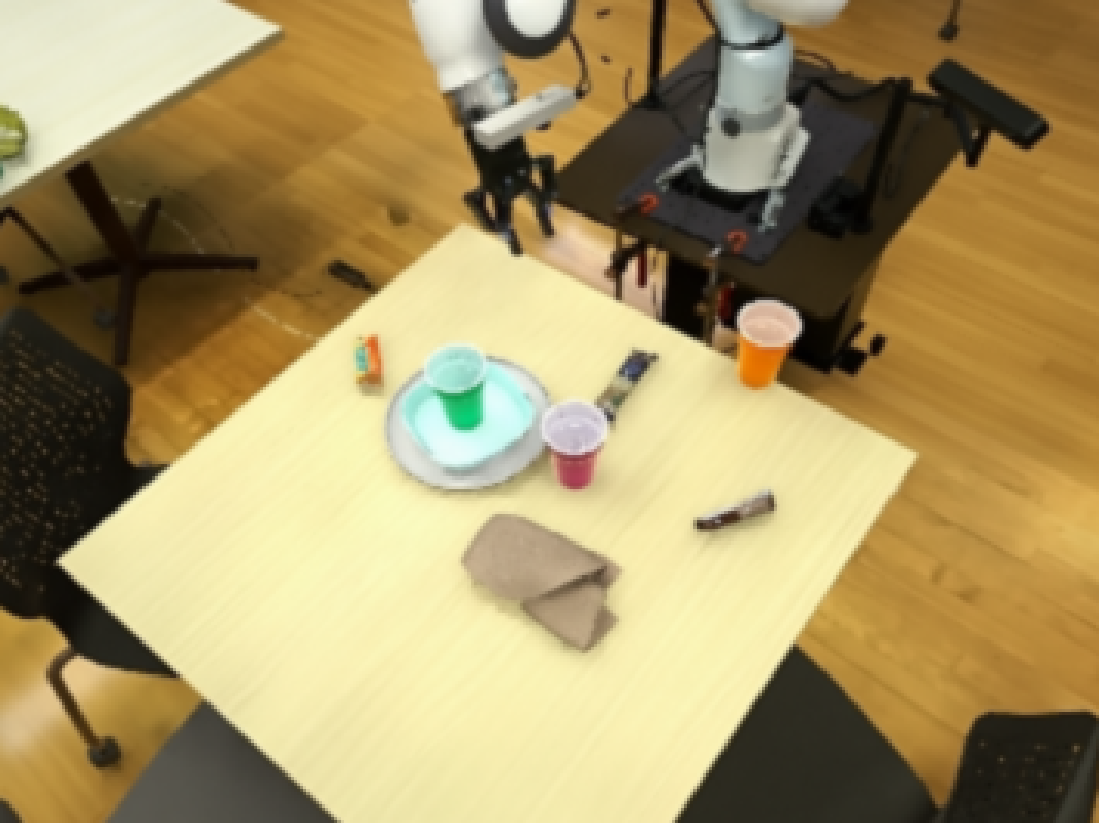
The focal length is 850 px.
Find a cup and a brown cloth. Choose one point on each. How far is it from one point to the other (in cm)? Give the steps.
Cup: pixel (574, 431), depth ≈ 124.3 cm
Brown cloth: pixel (521, 567), depth ≈ 114.9 cm
Offset in the image plane ≈ 20.6 cm
Depth offset = 124.3 - 114.9 = 9.4 cm
Straight-line distance = √(offset in the image plane² + depth offset²) = √(20.6² + 9.4²) = 22.6 cm
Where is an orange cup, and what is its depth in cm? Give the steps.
Pixel: (769, 338)
Edge pixels: (740, 377), (779, 303)
Span in the image = √((779 - 740)² + (377 - 303)²) = 84 px
True span ≈ 12.4 cm
Distance = focal length · true span / span in the image = 850 · 12.4 / 84 = 125.5 cm
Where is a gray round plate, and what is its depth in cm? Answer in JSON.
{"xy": [512, 468], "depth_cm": 128.1}
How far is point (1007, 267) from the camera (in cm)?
246.2
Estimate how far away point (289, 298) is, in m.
2.530
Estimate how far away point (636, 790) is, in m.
1.024
